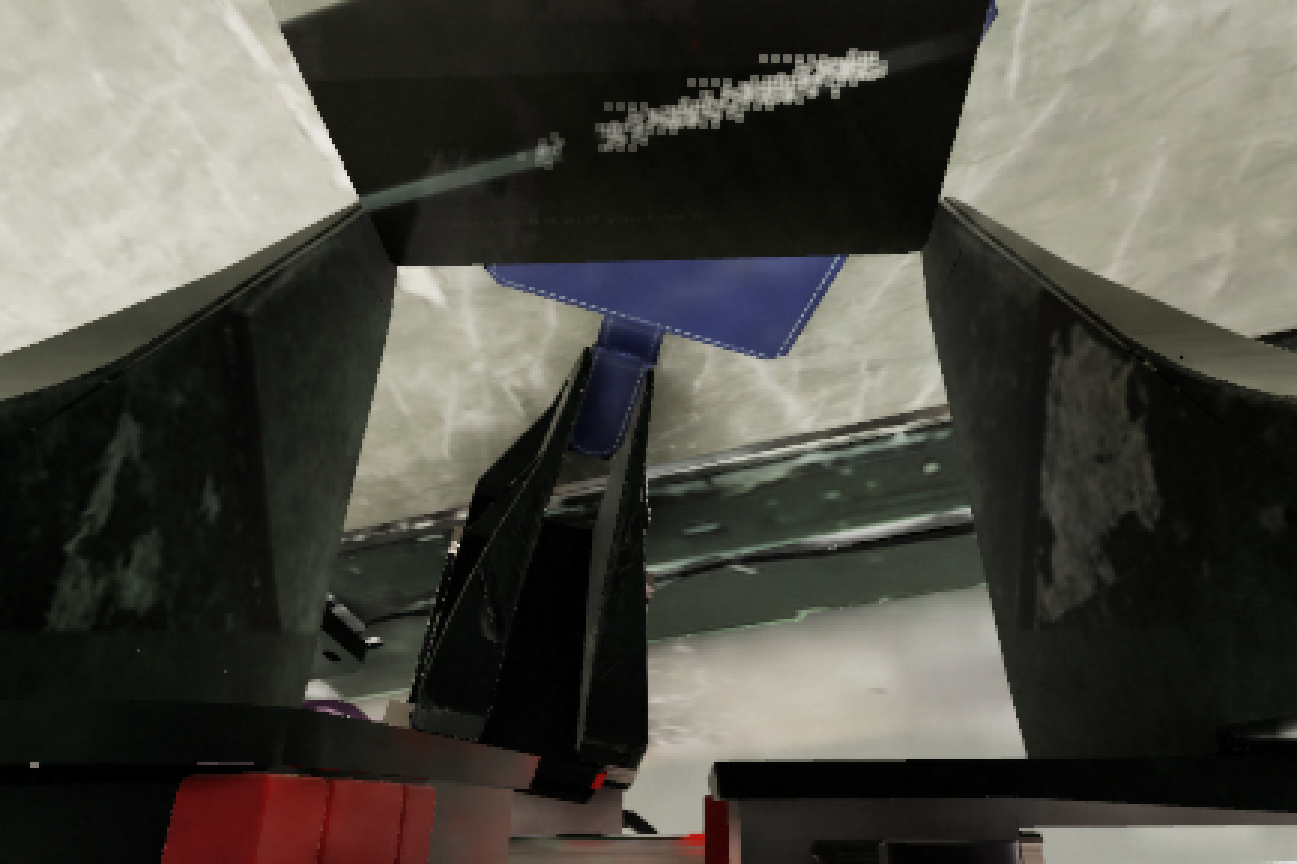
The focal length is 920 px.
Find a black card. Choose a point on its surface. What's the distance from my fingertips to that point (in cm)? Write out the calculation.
Where the fingertips would meet: pixel (652, 186), depth ≈ 14.1 cm
Black card: pixel (775, 147), depth ≈ 12.8 cm
Ahead = object depth - fingertip depth = 12.8 - 14.1 = -1.3 cm
Right of the fingertips ≈ 1.8 cm
Down from the fingertips ≈ -0.4 cm
Distance = √(ahead² + right² + down²) = √((-1.3)² + 1.8² + (-0.4)²) = 2.3 cm
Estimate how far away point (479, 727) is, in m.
0.268
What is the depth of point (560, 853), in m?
0.099
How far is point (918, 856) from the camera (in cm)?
6.1
